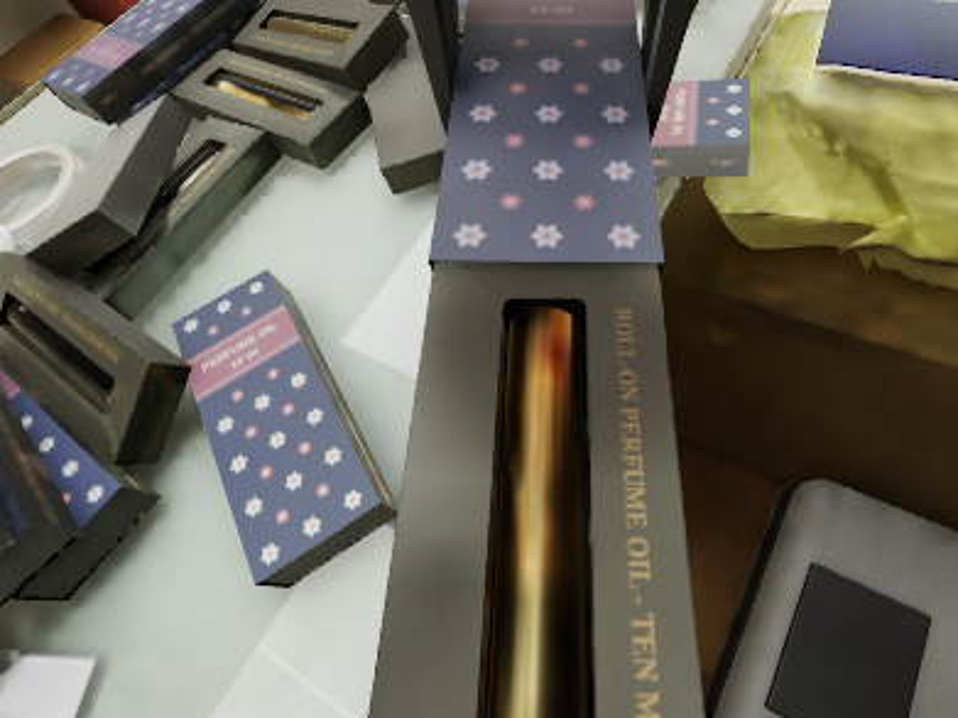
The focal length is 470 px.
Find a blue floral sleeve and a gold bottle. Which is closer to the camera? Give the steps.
Blue floral sleeve: pixel (554, 64), depth ≈ 15.1 cm
Gold bottle: pixel (545, 518), depth ≈ 9.4 cm
Comparison: 9.4 < 15.1
Closer to the camera: gold bottle
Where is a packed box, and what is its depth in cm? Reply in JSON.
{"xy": [1, 425], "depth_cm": 22.8}
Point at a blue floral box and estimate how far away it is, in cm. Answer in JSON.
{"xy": [302, 488], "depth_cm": 20.7}
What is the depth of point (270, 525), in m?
0.203
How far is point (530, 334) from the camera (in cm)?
11.2
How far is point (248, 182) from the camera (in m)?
0.329
